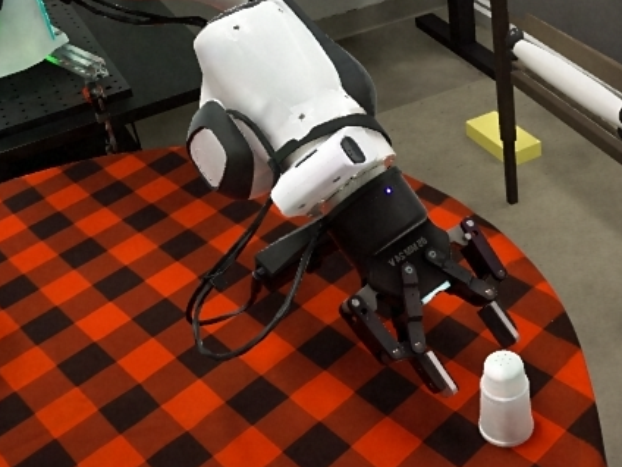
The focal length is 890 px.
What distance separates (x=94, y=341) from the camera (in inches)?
34.50

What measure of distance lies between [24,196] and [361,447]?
23.53 inches

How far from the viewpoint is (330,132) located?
26.46 inches

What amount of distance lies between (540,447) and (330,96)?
316 millimetres

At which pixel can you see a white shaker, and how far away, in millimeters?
(505, 372), 659 millimeters

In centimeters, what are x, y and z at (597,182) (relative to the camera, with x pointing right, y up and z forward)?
(73.2, 12.9, 221.8)

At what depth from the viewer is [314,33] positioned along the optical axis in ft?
2.707

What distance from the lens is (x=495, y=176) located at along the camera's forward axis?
2313 mm

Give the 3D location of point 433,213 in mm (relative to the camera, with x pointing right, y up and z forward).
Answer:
(133, 22, 956)

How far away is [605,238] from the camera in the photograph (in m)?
2.036

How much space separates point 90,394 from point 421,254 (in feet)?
1.081

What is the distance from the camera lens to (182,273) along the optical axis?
941mm

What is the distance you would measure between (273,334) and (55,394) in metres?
0.198

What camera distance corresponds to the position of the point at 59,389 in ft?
2.724

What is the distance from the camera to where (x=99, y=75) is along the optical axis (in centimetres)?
130.3
